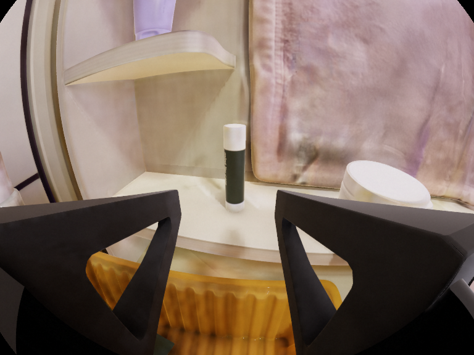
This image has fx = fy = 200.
Are the gripper and the surface at [270, 198] aligned to within 0.9 inches? (Y/N)
=> N.
Along the line the hand is pointing, how far ahead of the fingertips does the lip balm stick at [238, 158] lie? Measure in inches. Number only.
=> 2.2
Is the surface at [270, 198] beyond where the jaws end up after a 2 inches advance along their pointing direction? (Y/N)
=> Y.
How far left/right, up/down and in/out from the fingertips is the surface at [237, 207]? Measure in inches.
=> right by 0.2, down by 1.4 and forward by 2.3
hmm, the surface at [37, 190]... left of my hand or right?
=> left
What's the left-right separation from the fingertips to the lip balm stick at [238, 158]? Measure in inches.
=> right by 0.2
I'm the arm. In my wrist camera, how far is the lip balm stick at [238, 158] above or below where I'm pointing? Measure in inches.
=> up by 0.2
